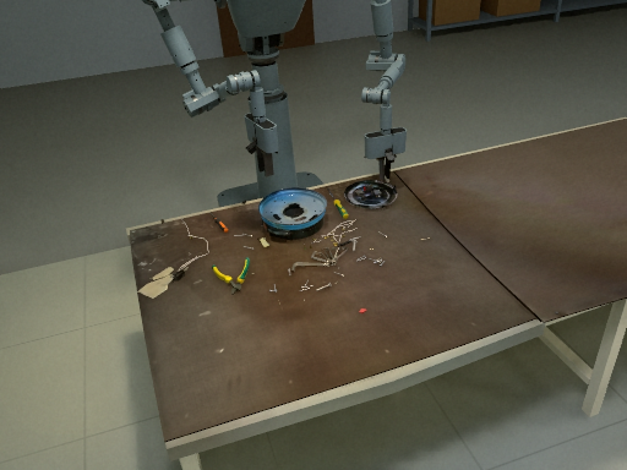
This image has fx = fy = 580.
- Between the blue metal housing pan at <290, 196> and the shiny round cover at <386, 196>, how far is it, in cm? Round it. Write numbers in words.
- thirty-six centimetres
- Need the closer of the spot at <474, 202> and the spot at <441, 313> to the camera.
- the spot at <441, 313>
- Find the real distance, not the image one, between the beige sheet at <156, 289> and the black plastic ring at <270, 229>. Report lengths in cm. Round it. Write numbers in words.
- forty-three centimetres
- How far away from the viewer does the spot at <484, 196> sit, in cm? Round it. Write numbers in words.
- two hundred thirteen centimetres
- Quick one: depth of the beige sheet at <156, 289>, in cm? Round it. Write numbers in words.
- one hundred seventy-seven centimetres
- Checking: how far is the spot at <616, 130> from my camera right now, in cm? Round it. Write numbers in words.
- two hundred fifty-one centimetres
- Could you check if the black plastic ring at <270, 229> is closer to the camera than 300 centimetres? (Y/N)
- Y
